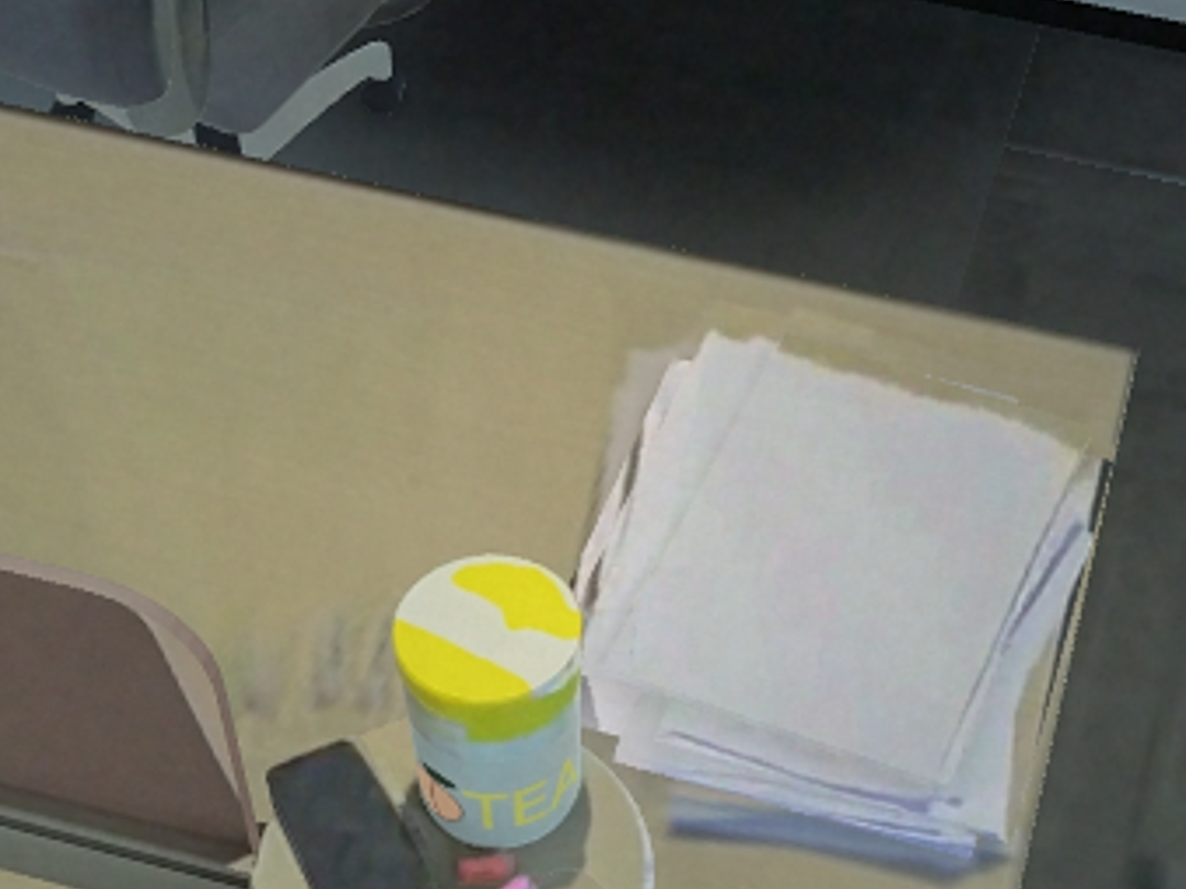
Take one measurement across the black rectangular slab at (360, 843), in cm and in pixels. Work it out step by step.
True span ~ 5.2 cm
Opposite edges: (301, 870), (405, 823)
Apparent span = sqrt((405 - 301)**2 + (870 - 823)**2) = 114 px
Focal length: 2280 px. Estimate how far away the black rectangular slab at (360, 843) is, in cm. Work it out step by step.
Distance = focal length * true span / apparent span = 2280 * 5.2 / 114 = 104.0 cm
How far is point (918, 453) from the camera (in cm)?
143.0
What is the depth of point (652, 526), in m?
1.39
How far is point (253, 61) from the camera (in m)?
2.12
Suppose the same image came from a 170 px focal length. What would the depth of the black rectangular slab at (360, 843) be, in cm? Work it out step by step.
Distance = focal length * true span / apparent span = 170 * 5.2 / 114 = 7.8 cm
